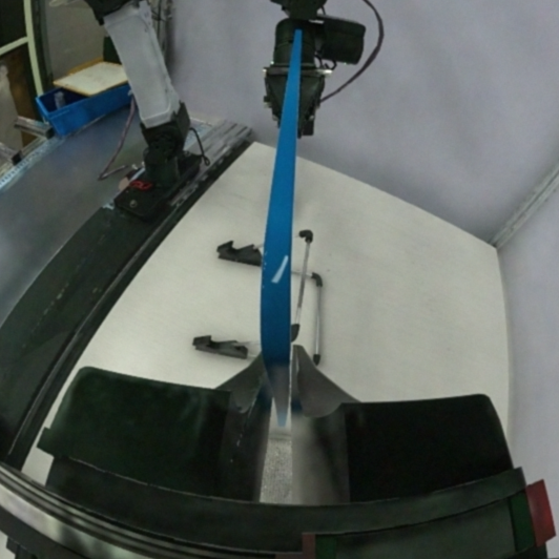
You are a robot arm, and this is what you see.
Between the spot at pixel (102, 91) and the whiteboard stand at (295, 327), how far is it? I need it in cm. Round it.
about 78 centimetres
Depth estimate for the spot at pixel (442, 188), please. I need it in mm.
about 644 millimetres
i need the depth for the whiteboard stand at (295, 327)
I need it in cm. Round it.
about 30 centimetres
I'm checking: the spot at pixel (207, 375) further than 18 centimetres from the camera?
yes
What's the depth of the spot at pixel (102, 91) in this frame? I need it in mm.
about 579 millimetres
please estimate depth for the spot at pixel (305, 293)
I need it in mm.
about 464 millimetres
